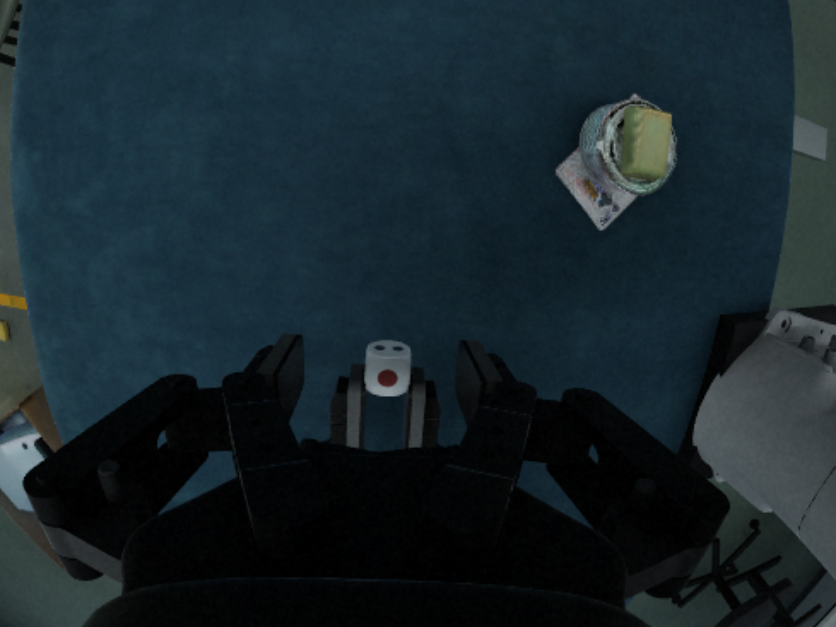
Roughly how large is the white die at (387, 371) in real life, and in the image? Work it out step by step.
Actual span ≈ 2.3 cm
Edge pixels: (387, 339), (387, 396)
Apparent span = 396 - 339 = 57 px
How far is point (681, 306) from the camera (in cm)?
28.7
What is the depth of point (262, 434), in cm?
7.6
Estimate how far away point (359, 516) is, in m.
0.063
